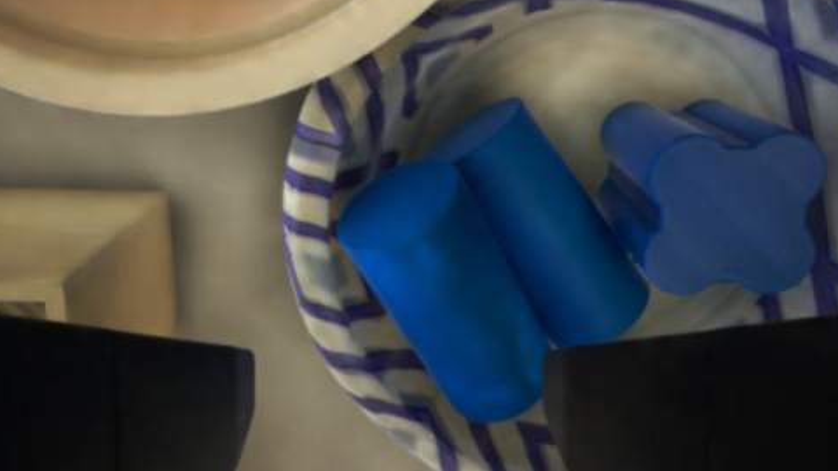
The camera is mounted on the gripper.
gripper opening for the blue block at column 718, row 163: 5 cm
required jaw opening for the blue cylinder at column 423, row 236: 3 cm
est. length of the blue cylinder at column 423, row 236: 6 cm
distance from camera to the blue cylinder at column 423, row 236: 14 cm
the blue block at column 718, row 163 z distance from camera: 15 cm
